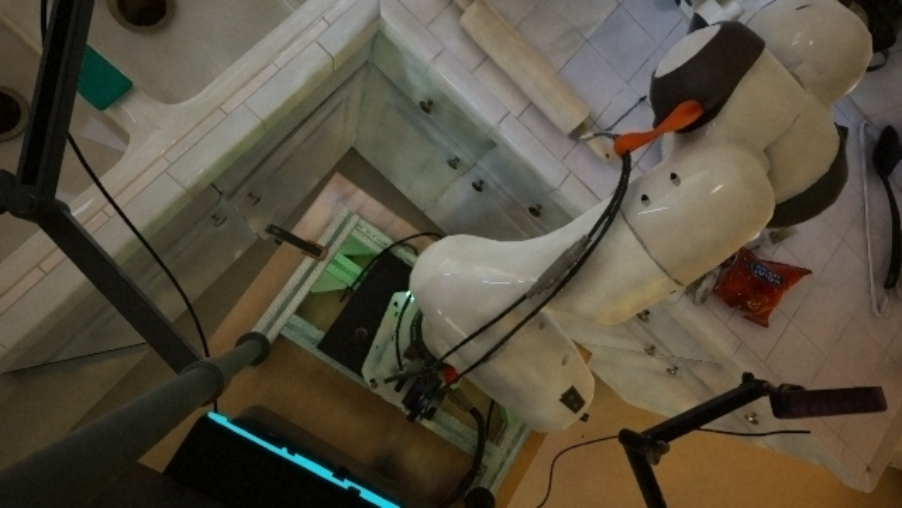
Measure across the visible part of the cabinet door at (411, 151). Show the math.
Physical size ≈ 29.8 cm
Opposite edges: (363, 105), (448, 187)
Size in the image = sqrt((448 - 363)^2 + (187 - 105)^2) = 118 px
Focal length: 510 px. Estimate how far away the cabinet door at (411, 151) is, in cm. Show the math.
Depth = focal length * physical size / size in the image = 510 * 29.8 / 118 = 128.8 cm
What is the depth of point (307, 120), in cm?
103.8
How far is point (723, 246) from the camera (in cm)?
43.7
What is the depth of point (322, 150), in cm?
132.0
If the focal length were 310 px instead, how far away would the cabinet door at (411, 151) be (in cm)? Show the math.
Depth = focal length * physical size / size in the image = 310 * 29.8 / 118 = 78.3 cm
